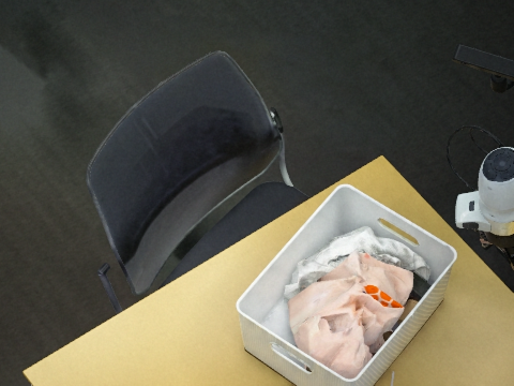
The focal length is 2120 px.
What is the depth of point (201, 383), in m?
4.208
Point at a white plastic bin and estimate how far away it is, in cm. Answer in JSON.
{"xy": [263, 294], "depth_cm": 421.9}
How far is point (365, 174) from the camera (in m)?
4.491
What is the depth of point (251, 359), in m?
4.237
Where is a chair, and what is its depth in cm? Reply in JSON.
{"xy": [214, 92], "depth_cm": 447.7}
